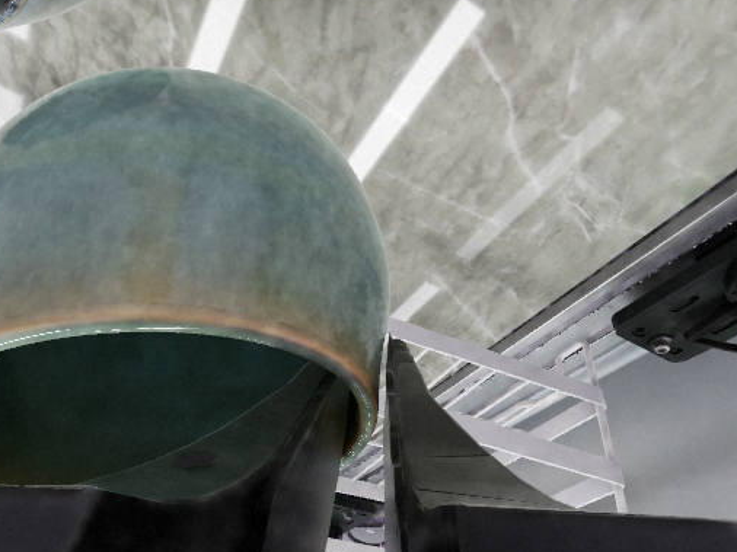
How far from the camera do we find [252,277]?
0.299 feet

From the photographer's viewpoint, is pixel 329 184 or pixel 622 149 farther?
pixel 622 149

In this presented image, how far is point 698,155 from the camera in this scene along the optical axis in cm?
26.0

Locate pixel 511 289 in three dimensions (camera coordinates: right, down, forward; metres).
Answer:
(0.101, 0.009, 0.351)

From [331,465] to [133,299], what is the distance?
58 millimetres

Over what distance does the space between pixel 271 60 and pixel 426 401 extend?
201 mm

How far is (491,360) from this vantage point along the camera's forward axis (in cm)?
32.3

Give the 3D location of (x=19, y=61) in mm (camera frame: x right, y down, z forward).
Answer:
(-169, -105, 257)

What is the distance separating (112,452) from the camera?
14.9 centimetres

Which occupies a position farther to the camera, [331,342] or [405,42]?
[405,42]

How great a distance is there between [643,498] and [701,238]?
0.456 m

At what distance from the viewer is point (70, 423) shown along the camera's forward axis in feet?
0.485

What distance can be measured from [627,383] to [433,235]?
241 mm

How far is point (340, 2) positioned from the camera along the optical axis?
22.1 cm

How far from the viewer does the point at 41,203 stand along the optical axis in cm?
9.0

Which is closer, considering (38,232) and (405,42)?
(38,232)

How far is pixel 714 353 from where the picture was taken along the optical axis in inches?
15.20
